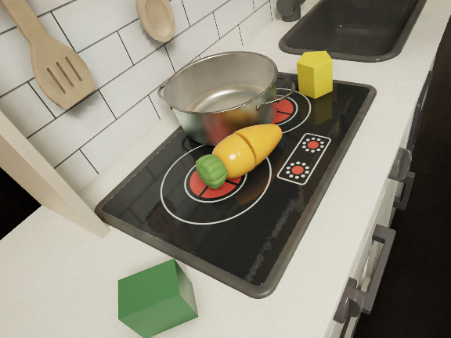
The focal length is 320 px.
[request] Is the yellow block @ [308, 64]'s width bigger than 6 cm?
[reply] no
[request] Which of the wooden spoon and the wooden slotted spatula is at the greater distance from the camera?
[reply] the wooden spoon
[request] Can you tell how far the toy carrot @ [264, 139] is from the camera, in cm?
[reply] roughly 28.7 cm
